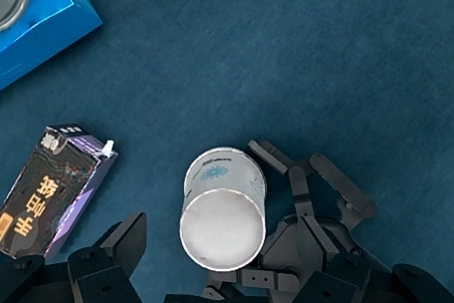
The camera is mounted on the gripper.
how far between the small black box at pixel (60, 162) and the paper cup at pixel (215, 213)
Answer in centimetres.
13.7
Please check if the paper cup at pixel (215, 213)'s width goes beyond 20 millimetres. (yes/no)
Yes
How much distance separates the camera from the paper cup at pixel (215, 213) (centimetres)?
15.2
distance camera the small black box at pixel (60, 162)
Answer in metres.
0.206
